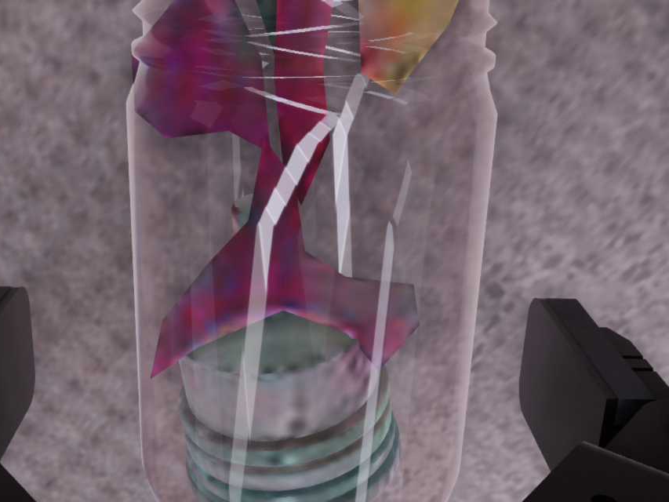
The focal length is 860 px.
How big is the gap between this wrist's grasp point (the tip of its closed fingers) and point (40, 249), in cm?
5.5

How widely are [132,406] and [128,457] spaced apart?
0.013 meters

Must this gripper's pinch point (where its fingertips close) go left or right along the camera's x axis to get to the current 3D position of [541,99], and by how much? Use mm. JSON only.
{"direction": "right", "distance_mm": 50}

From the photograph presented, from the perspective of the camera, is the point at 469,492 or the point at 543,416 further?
the point at 469,492

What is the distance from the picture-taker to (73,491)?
194 millimetres

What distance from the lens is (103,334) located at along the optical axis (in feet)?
0.593

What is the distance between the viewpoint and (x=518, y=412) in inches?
7.55

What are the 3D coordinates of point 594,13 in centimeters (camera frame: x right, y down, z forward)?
(4.9, -4.4, 16.2)

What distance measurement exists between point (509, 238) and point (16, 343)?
97mm

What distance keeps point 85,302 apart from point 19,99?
0.043 metres

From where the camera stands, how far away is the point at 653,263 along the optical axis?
0.593ft

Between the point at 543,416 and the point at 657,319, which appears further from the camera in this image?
the point at 657,319

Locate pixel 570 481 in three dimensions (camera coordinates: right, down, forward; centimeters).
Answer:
(2.3, 2.3, 8.5)

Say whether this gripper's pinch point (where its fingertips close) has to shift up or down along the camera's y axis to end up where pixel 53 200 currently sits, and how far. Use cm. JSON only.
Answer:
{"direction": "up", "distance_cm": 2.4}

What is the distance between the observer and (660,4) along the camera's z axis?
162 mm

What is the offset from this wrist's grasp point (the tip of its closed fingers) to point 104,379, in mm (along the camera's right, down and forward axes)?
(-40, 14, 29)

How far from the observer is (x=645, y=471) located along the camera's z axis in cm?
8.8

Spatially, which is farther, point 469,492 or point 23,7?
point 469,492

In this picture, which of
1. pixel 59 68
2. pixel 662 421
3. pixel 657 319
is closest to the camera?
pixel 662 421

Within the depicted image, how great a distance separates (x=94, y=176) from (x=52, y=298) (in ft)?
0.093

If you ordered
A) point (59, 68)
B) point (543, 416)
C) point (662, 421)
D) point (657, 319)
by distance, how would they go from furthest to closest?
point (657, 319) → point (59, 68) → point (543, 416) → point (662, 421)

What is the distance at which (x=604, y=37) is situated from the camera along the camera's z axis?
6.46 inches

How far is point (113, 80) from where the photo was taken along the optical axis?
0.534 feet

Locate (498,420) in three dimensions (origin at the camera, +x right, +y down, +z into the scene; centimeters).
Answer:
(3.6, 3.8, 19.2)

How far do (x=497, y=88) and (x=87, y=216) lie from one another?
0.084 meters

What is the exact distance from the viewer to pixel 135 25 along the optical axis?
0.159 m
